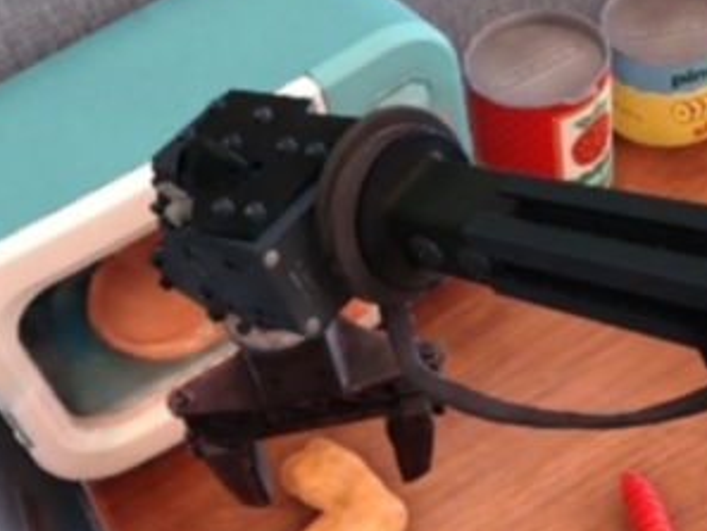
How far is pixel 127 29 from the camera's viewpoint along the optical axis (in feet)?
1.651

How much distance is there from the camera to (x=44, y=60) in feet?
1.647

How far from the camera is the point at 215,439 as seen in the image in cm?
43.1

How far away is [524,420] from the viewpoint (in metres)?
0.282

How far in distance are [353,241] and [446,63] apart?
0.223 meters

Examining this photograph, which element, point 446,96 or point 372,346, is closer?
point 372,346

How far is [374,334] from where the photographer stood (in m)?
0.437

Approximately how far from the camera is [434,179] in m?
0.282

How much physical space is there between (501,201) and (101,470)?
0.321 meters

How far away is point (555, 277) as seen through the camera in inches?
10.17

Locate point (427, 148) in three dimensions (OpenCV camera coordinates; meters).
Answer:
(0.017, -0.028, 0.290)

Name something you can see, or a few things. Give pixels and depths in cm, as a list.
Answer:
- chicken wing [332, 470]: 49.8 cm
- spoon [651, 522]: 46.3 cm

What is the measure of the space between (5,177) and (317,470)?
174mm

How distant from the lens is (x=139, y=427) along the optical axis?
52.8 cm

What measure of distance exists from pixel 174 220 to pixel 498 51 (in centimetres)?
27.1

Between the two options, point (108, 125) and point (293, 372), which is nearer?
point (293, 372)

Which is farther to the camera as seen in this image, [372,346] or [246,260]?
[372,346]

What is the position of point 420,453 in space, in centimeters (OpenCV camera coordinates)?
(2.5, 7.0, 45.5)
